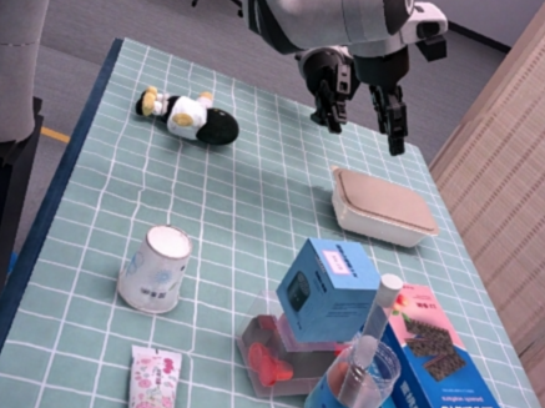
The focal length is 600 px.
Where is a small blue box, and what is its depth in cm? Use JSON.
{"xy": [332, 283], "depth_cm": 58.2}
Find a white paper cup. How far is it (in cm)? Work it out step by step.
Position in the image: (161, 262)
Edges: (135, 308), (185, 232)
Apparent size = sqrt((185 - 135)**2 + (308 - 232)**2) = 91 px
True size ~ 10.2 cm
Distance from the camera = focal length * true size / apparent size = 600 * 10.2 / 91 = 67.3 cm
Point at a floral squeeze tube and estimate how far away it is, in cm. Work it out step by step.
Position in the image: (151, 384)
Edges: (129, 391), (175, 394)
Apparent size = sqrt((175 - 129)**2 + (394 - 391)**2) = 46 px
True size ~ 4.5 cm
Distance from the camera = focal length * true size / apparent size = 600 * 4.5 / 46 = 58.7 cm
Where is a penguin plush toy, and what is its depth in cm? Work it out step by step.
Position in the image: (210, 126)
Edges: (138, 100), (237, 125)
Apparent size = sqrt((237 - 138)**2 + (125 - 100)**2) = 102 px
True size ~ 17.0 cm
Distance from the camera = focal length * true size / apparent size = 600 * 17.0 / 102 = 100.0 cm
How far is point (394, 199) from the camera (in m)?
1.013
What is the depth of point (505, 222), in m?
1.457
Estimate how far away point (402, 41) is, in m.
0.784
